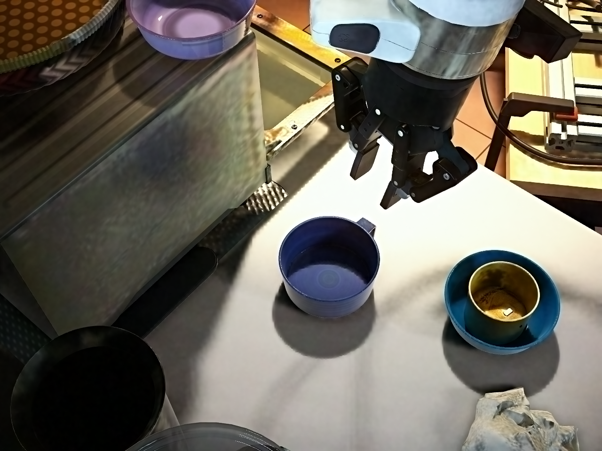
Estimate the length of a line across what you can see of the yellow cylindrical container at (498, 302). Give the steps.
True size ≈ 6.6 cm
Endpoints: (468, 287), (529, 318)
Size in the image = √((529 - 468)² + (318 - 287)²) = 68 px
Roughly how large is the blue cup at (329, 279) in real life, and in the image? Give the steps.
True size ≈ 11.3 cm
Endpoints: (329, 215), (329, 318)
Size in the image = 318 - 215 = 103 px
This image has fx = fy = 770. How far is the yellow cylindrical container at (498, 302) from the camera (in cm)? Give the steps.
Distance = focal length · true size / size in the image = 770 · 6.6 / 68 = 74.7 cm
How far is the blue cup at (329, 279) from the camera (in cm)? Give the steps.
Distance = focal length · true size / size in the image = 770 · 11.3 / 103 = 84.5 cm
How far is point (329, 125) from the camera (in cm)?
99.3
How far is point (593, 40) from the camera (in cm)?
127.6
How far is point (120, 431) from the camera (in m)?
0.761
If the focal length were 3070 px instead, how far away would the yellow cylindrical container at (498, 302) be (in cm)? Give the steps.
Distance = focal length · true size / size in the image = 3070 · 6.6 / 68 = 298.0 cm
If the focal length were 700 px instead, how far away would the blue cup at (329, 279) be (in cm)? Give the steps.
Distance = focal length · true size / size in the image = 700 · 11.3 / 103 = 76.8 cm
